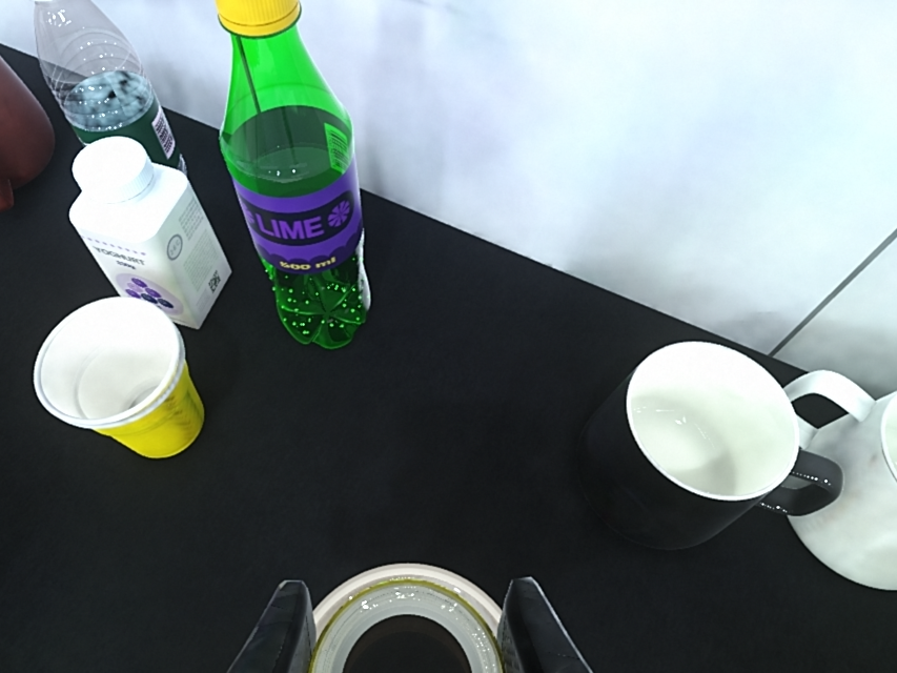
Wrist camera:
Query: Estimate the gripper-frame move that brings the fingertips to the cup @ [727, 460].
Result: Move the gripper 18.9 cm right, 12.0 cm down and 23.8 cm forward.
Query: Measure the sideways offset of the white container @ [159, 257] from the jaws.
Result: 14.6 cm left or so.
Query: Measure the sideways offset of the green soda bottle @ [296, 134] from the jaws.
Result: 4.8 cm left or so.
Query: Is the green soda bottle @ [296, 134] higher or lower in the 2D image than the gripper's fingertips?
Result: The green soda bottle @ [296, 134] is higher in the 2D image.
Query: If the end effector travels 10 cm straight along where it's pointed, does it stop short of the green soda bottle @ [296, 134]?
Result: yep
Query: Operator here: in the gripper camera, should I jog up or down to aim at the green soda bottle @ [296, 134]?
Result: Up.
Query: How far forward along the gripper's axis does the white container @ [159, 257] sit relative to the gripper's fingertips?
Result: Estimated 27.5 cm.
